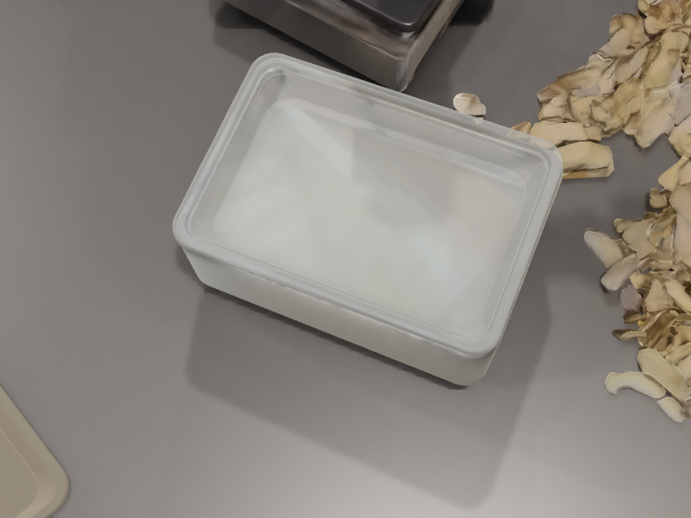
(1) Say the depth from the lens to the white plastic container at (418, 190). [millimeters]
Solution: 708 mm
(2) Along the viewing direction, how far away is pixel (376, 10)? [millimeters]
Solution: 776 mm
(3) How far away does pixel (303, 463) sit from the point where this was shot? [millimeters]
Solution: 746 mm
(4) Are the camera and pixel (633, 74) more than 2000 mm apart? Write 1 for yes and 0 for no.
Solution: 0
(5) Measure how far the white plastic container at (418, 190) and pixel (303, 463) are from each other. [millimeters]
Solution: 223 mm
